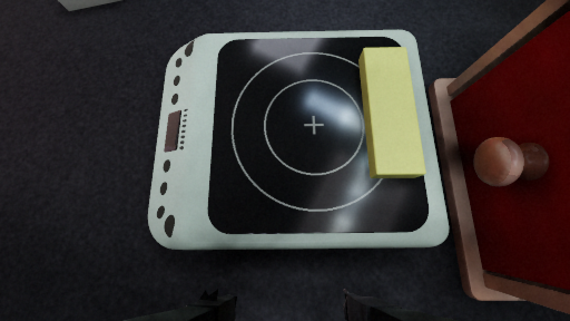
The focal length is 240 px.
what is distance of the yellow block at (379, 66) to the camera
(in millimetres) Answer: approx. 143 millimetres
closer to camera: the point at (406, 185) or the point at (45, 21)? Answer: the point at (406, 185)
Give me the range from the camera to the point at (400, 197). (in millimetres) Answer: approx. 136 millimetres
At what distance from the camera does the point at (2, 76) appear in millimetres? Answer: approx. 198 millimetres
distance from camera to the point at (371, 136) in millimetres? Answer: approx. 135 millimetres
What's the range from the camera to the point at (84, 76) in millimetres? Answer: approx. 197 millimetres
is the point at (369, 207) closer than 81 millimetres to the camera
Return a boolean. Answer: false
